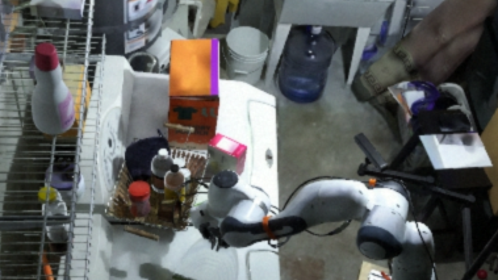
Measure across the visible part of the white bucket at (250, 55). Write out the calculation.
Actual size ~ 22.3 cm
Edges: (226, 49), (265, 59)
Apparent size = sqrt((265 - 226)**2 + (59 - 49)**2) = 40 px
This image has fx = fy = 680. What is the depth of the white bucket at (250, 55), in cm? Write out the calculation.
Distance from the camera = focal length * actual size / apparent size = 680 * 22.3 / 40 = 379.1 cm
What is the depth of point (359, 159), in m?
3.830
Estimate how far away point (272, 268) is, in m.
2.330
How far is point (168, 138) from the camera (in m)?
2.397
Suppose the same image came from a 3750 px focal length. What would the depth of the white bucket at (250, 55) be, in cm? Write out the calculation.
Distance from the camera = focal length * actual size / apparent size = 3750 * 22.3 / 40 = 2090.6 cm
